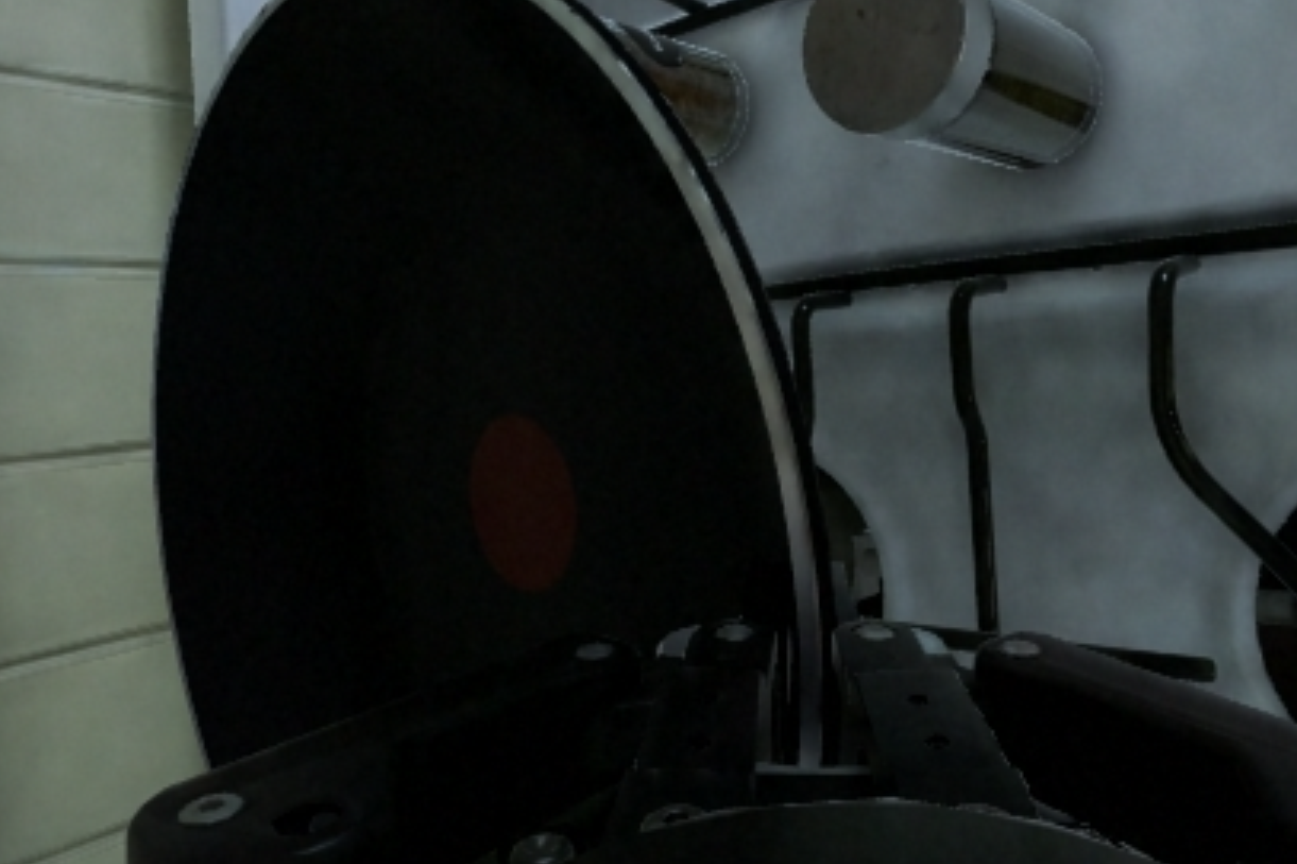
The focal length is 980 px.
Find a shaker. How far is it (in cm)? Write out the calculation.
Position in the image: (1037, 106)
Edge pixels: (987, 162), (1048, 19)
Size in pixels = sqrt((1048 - 987)**2 + (162 - 19)**2) = 155 px
Real size ~ 4.0 cm
Depth = focal length * real size / size in pixels = 980 * 4.0 / 155 = 25.3 cm
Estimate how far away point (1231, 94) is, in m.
0.27
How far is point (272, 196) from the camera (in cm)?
28.7
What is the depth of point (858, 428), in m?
0.37
